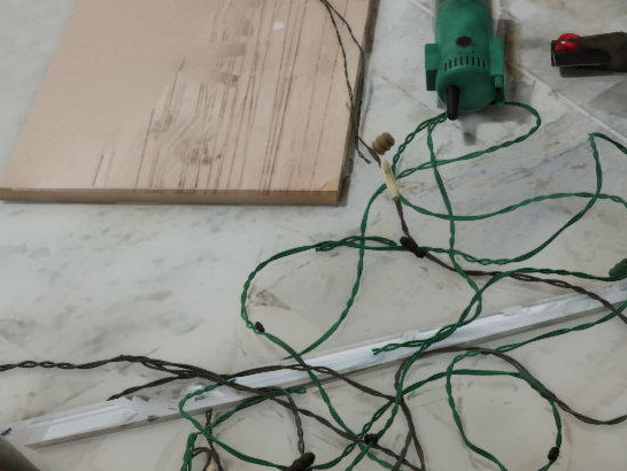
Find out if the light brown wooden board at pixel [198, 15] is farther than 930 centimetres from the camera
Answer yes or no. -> No
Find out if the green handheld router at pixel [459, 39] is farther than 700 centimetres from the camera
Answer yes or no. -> No
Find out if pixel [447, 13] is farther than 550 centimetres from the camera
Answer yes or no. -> No
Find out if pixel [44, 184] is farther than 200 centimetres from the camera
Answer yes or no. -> Yes
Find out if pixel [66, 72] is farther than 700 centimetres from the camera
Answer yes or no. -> No
